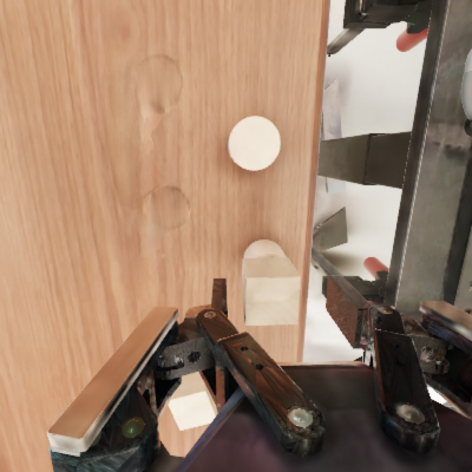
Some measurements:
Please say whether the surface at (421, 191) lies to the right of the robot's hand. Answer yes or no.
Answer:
yes
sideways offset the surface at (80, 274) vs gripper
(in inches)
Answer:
left: 5.3 inches
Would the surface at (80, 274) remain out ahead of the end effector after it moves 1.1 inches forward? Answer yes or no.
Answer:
yes
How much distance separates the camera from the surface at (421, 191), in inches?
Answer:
8.7 inches
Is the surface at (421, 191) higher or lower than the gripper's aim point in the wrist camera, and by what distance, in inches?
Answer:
up: 1.9 inches
